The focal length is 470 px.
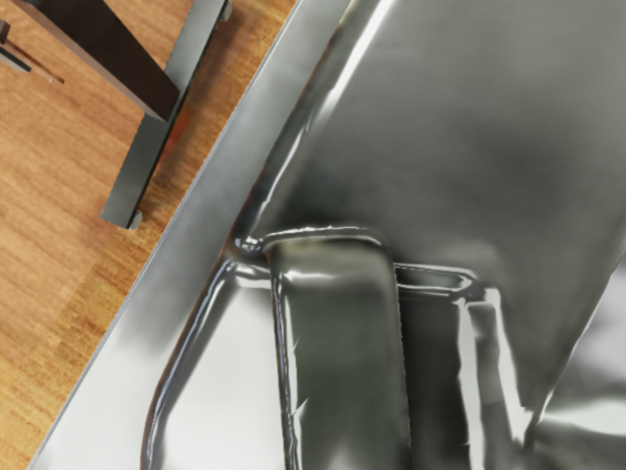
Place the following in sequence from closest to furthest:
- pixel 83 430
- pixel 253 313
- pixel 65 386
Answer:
1. pixel 253 313
2. pixel 83 430
3. pixel 65 386

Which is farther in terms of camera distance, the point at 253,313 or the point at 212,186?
the point at 212,186

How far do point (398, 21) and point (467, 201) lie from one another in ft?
0.14

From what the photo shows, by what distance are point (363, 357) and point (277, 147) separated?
52 millimetres

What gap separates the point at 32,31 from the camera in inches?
46.14

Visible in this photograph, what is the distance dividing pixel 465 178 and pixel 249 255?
50mm

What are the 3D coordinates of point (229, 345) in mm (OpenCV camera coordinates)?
(-20, 26, 109)

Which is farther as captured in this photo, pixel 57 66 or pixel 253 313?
pixel 57 66

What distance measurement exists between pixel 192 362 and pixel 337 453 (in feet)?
0.15

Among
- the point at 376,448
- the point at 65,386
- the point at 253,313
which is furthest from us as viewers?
the point at 65,386

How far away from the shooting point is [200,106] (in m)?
1.15

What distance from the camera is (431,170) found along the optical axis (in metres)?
0.10

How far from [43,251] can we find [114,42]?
638mm

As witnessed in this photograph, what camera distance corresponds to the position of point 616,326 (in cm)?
9.0

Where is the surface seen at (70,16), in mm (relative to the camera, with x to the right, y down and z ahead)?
(-335, -301, 634)

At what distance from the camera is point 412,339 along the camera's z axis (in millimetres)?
102

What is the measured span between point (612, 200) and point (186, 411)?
0.10 meters

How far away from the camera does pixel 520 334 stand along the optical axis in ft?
0.31

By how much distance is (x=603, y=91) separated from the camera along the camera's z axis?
0.10 metres

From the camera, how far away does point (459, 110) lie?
10.0 centimetres

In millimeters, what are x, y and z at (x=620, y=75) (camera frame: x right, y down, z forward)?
(63, -33, 97)

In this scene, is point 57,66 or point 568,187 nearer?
point 568,187

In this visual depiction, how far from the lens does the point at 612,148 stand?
9.6 centimetres
